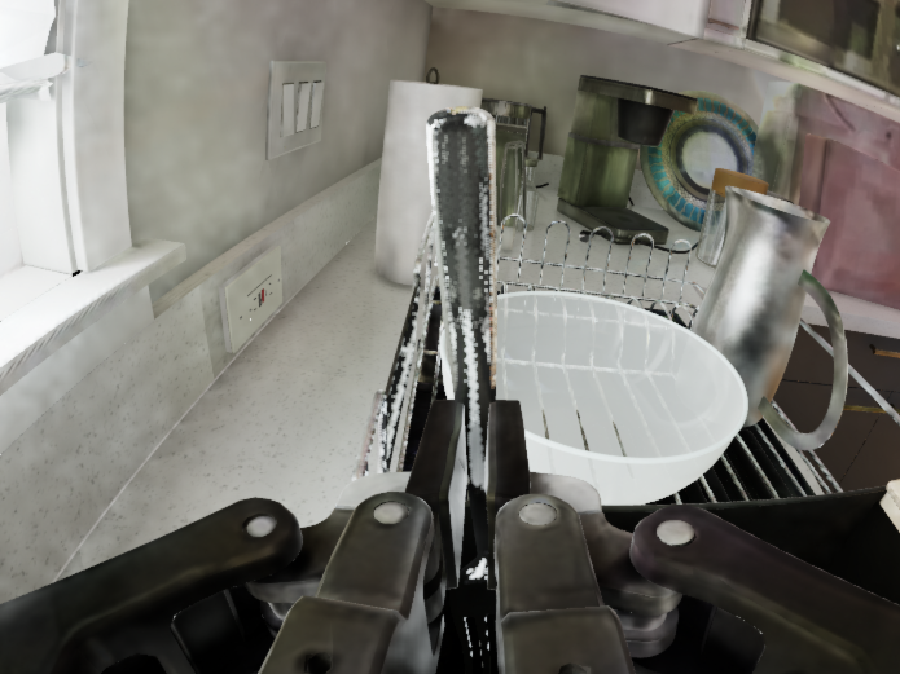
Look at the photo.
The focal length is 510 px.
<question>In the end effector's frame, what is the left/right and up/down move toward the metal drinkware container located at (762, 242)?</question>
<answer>Shift 18.1 cm right and 1.9 cm up.</answer>
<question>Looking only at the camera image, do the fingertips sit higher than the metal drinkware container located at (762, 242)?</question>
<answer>No.</answer>
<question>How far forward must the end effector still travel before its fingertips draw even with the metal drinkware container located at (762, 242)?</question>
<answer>About 20.6 cm along the axis.</answer>
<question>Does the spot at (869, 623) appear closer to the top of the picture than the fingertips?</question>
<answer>No.</answer>
